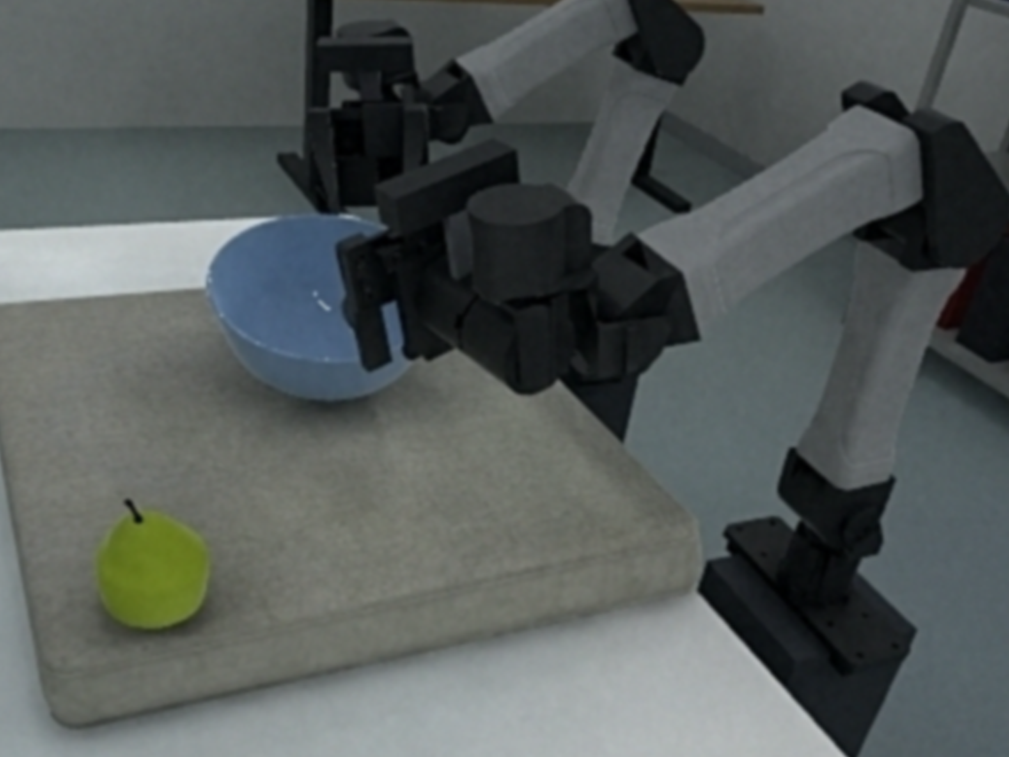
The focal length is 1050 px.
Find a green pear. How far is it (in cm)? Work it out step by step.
Pixel: (138, 567)
Endpoints: (98, 546), (202, 598)
Apparent span = √((202 - 98)² + (598 - 546)²) = 116 px
True span ≈ 7.1 cm
Depth = focal length · true span / apparent span = 1050 · 7.1 / 116 = 64.3 cm
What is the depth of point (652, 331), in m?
0.658
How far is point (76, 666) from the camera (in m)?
0.637
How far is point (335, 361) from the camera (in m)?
0.836
